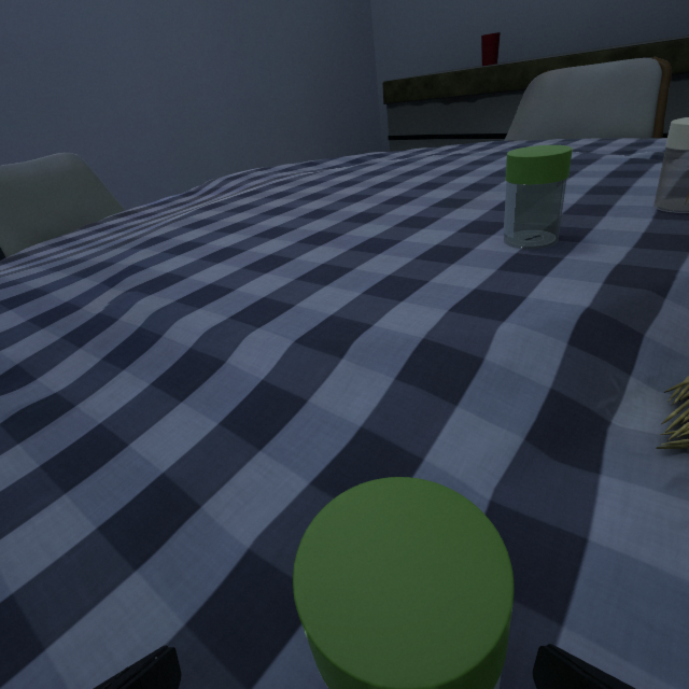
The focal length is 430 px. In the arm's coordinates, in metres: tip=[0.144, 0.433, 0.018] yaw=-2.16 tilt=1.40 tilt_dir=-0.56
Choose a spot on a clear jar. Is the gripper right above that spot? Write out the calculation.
Clear jar: pixel (542, 220)
Spot straight below the gripper: below the image
Offset right in the image ≈ 0.165 m
Offset up in the image ≈ 0.317 m
Image right, in the arm's axes = (cos(yaw), sin(yaw)) = (cos(-2.16), sin(-2.16)) = (-0.556, -0.831)
Image up, in the arm's axes = (-sin(yaw), cos(yaw)) = (0.831, -0.556)
Move = offset right × image right + offset up × image up = 0.165 × (-0.556, -0.831) + 0.317 × (0.831, -0.556) = (0.172, -0.313) m
New position = tip + move = (0.144, 0.433) + (0.172, -0.313) = (0.316, 0.120) m
Length of the move = √(0.172² + (-0.313)²) = 0.357 m
Lined up (within 0.02 m)? 0.357 ≥ 0.02, so no
